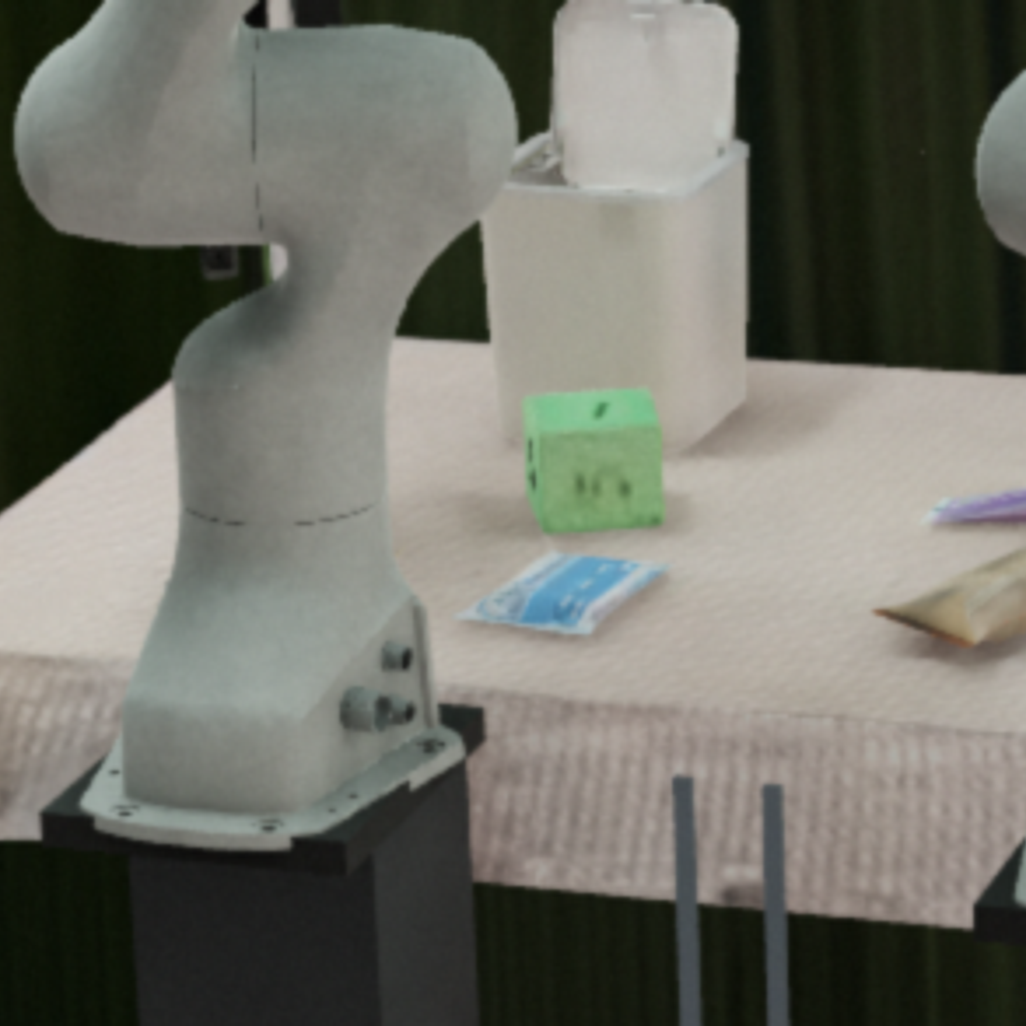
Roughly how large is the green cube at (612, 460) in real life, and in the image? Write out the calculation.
True span ≈ 8.2 cm
Opposite edges: (525, 464), (661, 458)
Span in the image = √((661 - 525)² + (464 - 458)²) = 136 px
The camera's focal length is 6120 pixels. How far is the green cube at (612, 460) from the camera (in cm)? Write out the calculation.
Distance from the camera = focal length · true span / span in the image = 6120 · 8.2 / 136 = 369.0 cm
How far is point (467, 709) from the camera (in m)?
3.278
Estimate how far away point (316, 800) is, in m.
3.150
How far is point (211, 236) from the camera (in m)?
3.130
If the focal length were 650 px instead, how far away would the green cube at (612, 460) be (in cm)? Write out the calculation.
Distance from the camera = focal length · true span / span in the image = 650 · 8.2 / 136 = 39.2 cm
